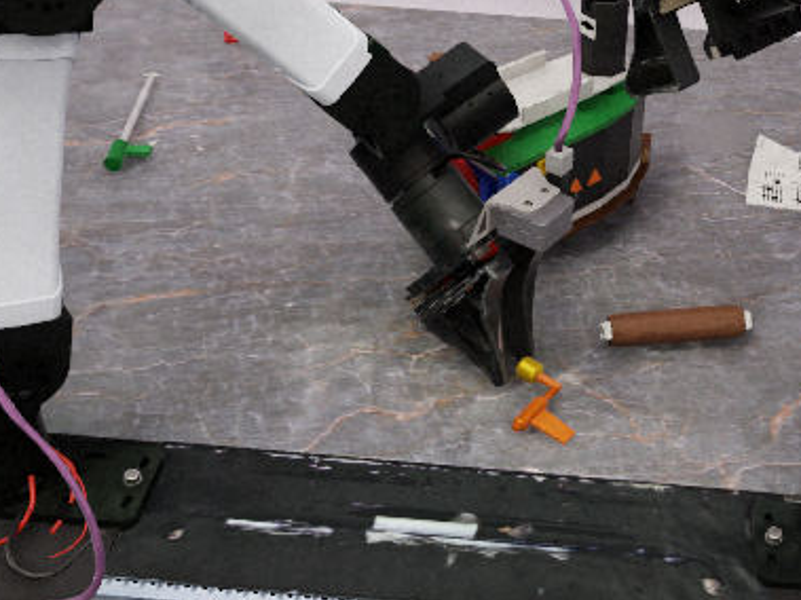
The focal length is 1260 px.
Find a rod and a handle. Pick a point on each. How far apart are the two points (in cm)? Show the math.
Rod: at (110, 161), depth ≈ 116.4 cm
Handle: at (658, 326), depth ≈ 99.7 cm
Difference across the image ≈ 51.5 cm
Depth difference = 116.4 - 99.7 = 16.7 cm
Distance = sqrt(difference across the image^2 + depth difference^2) = sqrt(51.5^2 + 16.7^2) = 54.1 cm
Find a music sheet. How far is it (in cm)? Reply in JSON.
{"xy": [783, 180], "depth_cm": 121.1}
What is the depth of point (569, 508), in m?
0.869
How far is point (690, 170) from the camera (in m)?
1.222
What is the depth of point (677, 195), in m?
1.186
